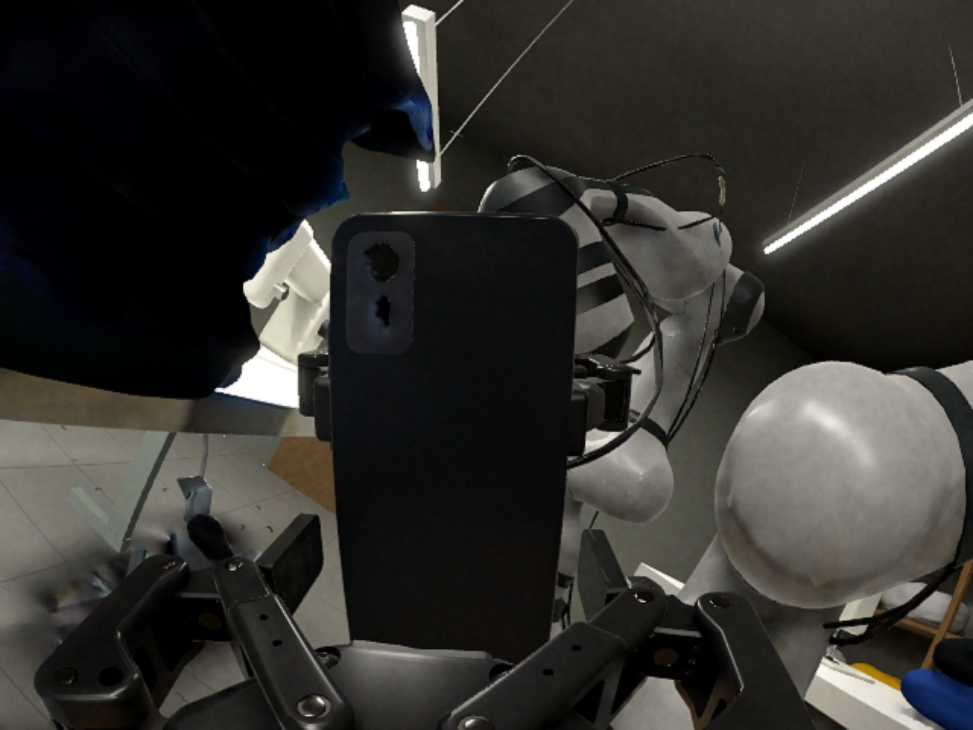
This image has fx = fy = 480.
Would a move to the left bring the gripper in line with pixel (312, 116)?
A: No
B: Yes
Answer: B
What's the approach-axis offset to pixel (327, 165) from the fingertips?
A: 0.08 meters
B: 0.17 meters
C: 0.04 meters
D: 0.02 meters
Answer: A
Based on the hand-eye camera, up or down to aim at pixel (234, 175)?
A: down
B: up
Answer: B
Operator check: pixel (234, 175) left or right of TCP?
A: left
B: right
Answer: A
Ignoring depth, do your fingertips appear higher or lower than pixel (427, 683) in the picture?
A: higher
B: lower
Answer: A
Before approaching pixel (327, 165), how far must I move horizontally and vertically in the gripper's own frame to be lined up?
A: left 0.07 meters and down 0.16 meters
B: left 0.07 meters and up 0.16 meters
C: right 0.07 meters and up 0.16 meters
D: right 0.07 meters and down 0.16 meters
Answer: B
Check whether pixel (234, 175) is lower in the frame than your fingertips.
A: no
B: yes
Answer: A
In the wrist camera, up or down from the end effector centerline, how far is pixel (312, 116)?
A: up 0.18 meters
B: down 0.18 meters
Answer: A
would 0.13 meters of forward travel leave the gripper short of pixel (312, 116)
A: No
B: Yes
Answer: A
